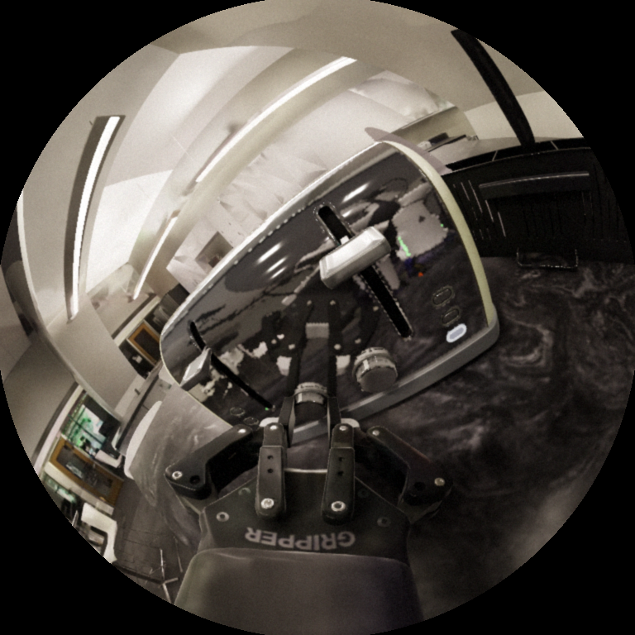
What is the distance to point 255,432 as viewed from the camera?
11.8 centimetres

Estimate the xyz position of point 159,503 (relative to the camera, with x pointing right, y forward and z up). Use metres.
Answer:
(-0.315, 0.248, -0.373)

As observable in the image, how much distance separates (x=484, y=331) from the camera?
13.2 cm

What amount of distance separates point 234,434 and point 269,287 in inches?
3.42

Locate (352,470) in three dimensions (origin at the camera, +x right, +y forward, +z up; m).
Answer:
(0.015, 0.079, -0.066)

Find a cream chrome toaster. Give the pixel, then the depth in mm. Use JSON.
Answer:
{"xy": [353, 307], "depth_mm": 125}

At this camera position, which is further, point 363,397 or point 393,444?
point 363,397

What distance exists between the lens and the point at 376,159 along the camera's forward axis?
99 millimetres

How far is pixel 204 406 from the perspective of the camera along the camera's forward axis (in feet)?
0.585

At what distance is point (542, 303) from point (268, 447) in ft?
0.782

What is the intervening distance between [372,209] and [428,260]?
4.2 centimetres

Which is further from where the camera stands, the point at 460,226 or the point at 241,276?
the point at 241,276

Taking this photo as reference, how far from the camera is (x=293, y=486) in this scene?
0.076 meters

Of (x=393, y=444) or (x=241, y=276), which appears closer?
(x=393, y=444)

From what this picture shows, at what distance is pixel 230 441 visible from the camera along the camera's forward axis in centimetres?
10.1

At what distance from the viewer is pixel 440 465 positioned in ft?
0.365

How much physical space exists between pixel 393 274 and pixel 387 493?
0.150m

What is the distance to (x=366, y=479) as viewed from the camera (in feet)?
0.450
